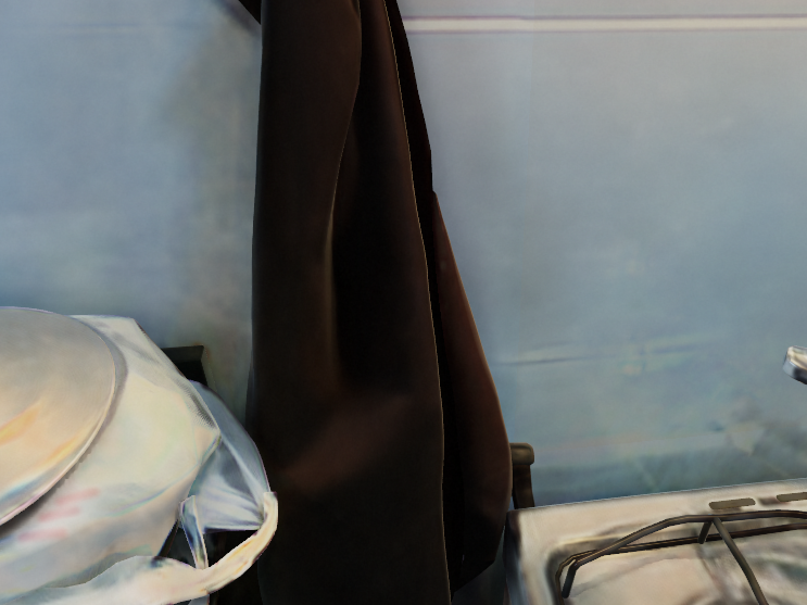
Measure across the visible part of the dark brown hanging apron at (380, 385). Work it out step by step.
True size ≈ 15.1 cm
Edges: (247, 387), (495, 384)
Apparent size = √((495 − 247)² + (387 − 384)²) = 248 px
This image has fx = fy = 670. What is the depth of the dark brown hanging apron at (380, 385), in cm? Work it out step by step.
Distance from the camera = focal length × true size / apparent size = 670 × 15.1 / 248 = 40.8 cm
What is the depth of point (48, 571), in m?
0.287
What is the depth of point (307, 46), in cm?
29.6
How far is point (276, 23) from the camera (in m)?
0.296
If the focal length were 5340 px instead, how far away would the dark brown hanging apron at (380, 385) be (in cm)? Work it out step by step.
Distance from the camera = focal length × true size / apparent size = 5340 × 15.1 / 248 = 325.1 cm
